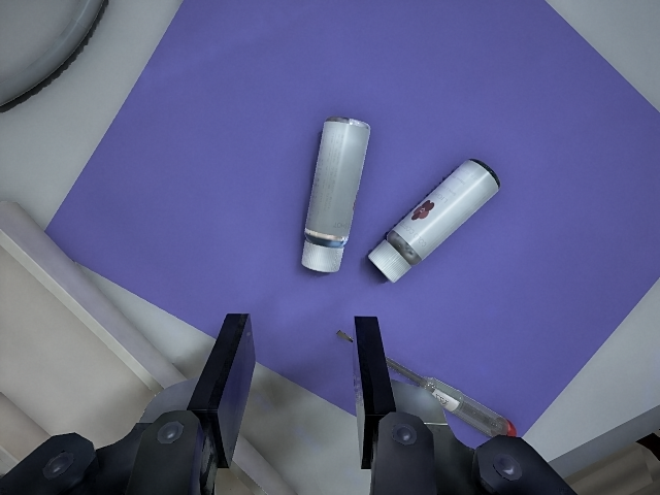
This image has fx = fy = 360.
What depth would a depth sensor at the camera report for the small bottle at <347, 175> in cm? About 17.7 cm
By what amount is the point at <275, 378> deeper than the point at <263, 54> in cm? About 4.1 cm
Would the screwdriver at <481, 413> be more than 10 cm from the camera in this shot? Yes
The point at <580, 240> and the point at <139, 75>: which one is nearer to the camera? The point at <139, 75>
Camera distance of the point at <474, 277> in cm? About 22.3 cm
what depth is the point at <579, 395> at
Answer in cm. About 25.2 cm
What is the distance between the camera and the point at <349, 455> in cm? About 24.2 cm
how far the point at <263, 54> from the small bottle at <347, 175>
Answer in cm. About 7.6 cm
